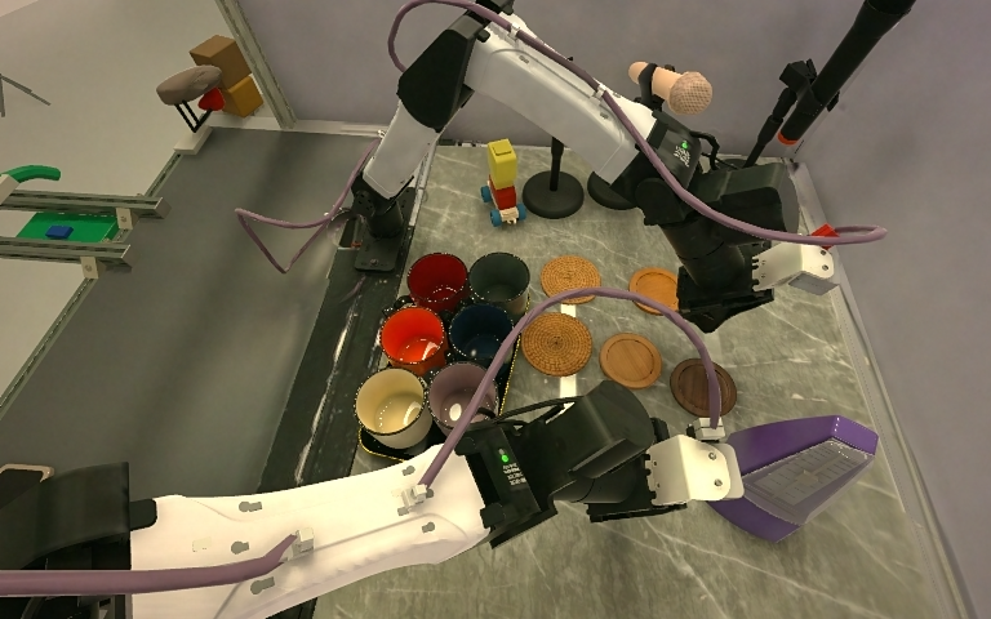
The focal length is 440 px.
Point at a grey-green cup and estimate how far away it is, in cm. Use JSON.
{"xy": [505, 276], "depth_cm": 70.4}
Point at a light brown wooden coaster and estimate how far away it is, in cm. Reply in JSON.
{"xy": [629, 361], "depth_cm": 65.6}
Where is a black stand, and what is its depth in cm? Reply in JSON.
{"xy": [545, 201], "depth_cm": 81.2}
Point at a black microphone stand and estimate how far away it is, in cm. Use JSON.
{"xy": [803, 79], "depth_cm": 64.2}
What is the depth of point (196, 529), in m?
0.186
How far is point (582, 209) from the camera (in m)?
0.825
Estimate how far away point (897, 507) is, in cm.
55.0
